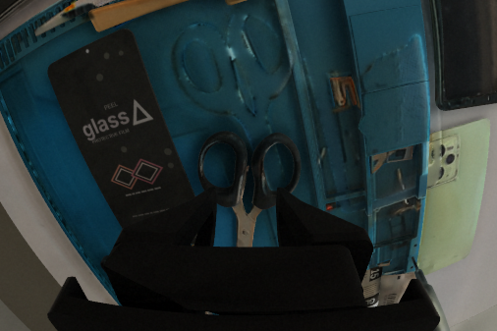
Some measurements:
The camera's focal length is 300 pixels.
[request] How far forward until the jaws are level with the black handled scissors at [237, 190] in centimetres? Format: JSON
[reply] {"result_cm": 3.1}
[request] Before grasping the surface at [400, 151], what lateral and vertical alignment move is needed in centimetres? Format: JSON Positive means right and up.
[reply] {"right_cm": 10.5, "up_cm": 1.2}
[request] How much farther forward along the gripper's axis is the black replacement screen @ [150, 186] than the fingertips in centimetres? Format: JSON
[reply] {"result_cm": 3.7}
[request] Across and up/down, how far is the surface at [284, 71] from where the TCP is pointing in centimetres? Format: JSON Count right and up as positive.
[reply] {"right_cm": 2.2, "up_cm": 6.1}
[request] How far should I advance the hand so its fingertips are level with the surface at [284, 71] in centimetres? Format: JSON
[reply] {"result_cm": 3.9}
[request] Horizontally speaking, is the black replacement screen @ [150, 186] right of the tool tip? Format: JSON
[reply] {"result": false}
